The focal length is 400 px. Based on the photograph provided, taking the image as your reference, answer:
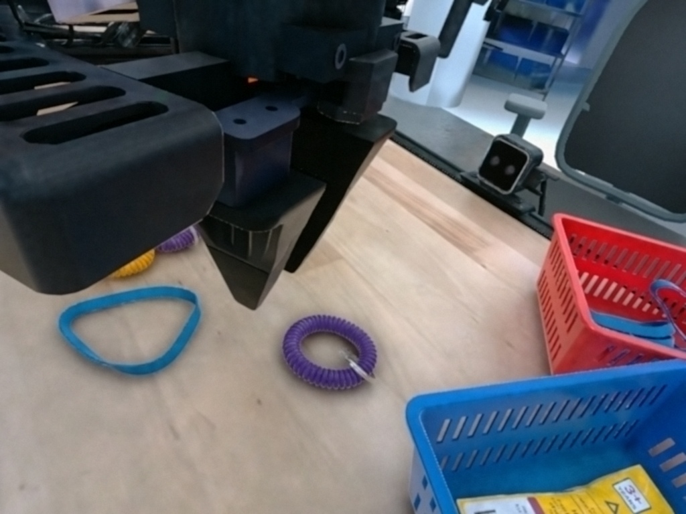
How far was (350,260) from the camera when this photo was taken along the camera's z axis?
0.285 meters

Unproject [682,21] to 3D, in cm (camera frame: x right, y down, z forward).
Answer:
(91.4, -63.4, 106.8)

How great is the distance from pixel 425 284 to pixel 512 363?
2.95 inches

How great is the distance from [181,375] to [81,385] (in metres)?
0.043

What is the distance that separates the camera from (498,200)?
1.291 ft

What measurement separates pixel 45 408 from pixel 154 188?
0.169 meters

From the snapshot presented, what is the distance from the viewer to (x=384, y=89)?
0.371ft

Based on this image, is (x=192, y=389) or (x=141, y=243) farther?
(x=192, y=389)

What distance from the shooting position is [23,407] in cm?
17.0

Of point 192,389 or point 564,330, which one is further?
point 564,330

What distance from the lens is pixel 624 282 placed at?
0.916ft

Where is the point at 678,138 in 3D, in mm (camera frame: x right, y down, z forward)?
(943, -334, 1112)

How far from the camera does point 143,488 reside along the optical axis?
0.155 m

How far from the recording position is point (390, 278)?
0.277m

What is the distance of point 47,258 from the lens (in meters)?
0.050

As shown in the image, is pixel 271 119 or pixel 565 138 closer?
pixel 271 119

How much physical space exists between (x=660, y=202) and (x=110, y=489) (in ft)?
4.878
